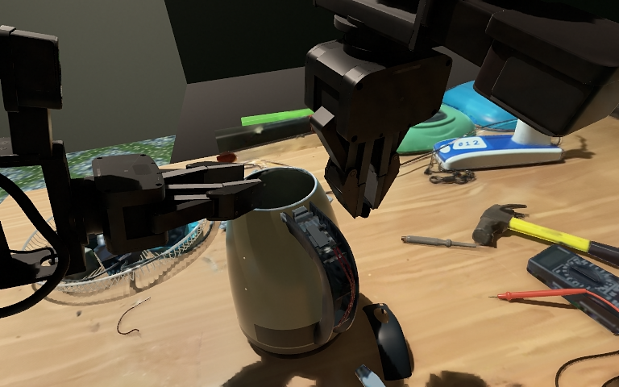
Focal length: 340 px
Find the distance between the grey screwdriver at (429, 239) and the camera.
55.0 cm, roughly.
20 cm: is the wire fan guard at (93, 281) farther than that from the camera?
Yep.
What's the distance from my viewpoint to the coiled black cord at (445, 180)?
Its depth is about 69.6 cm.
Not the pixel distance, the real one: how far is the coiled black cord at (445, 180) from the grey screwdriver at (429, 239)?
19.7 cm or so.
Is the black curved handle at (397, 351) farther from the camera than point (594, 52), or is it the other way around?
My answer is the black curved handle at (397, 351).
What's the range from the camera to the paint brush at (368, 375)?
37.5 cm.
how far away is point (453, 17) from the camera in this shot
Roughly 14.5 cm.
